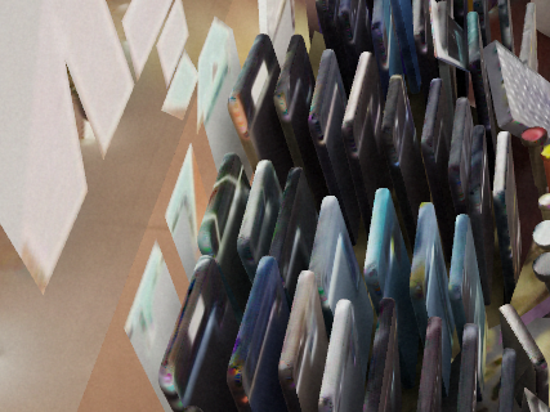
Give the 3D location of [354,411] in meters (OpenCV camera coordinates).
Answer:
(0.053, 0.136, 0.561)

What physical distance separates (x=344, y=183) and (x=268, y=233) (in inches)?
4.97

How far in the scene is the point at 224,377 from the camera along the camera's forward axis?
21.00 inches

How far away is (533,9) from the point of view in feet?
2.740

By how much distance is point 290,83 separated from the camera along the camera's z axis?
636 millimetres

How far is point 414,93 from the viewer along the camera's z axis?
837 mm

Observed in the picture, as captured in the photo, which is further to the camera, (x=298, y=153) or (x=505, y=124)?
(x=505, y=124)

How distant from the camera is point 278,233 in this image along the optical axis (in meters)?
0.549

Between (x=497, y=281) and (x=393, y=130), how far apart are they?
214 millimetres

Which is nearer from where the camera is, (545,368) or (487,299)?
(545,368)

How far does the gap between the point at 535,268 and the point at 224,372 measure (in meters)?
0.239

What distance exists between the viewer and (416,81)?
825 mm

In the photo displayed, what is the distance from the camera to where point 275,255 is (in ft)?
1.766

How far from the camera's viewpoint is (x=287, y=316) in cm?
55.1

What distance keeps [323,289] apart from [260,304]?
0.068m

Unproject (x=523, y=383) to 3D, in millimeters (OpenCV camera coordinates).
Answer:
(174, 124, 595)

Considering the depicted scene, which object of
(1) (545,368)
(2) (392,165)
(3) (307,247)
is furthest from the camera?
(2) (392,165)
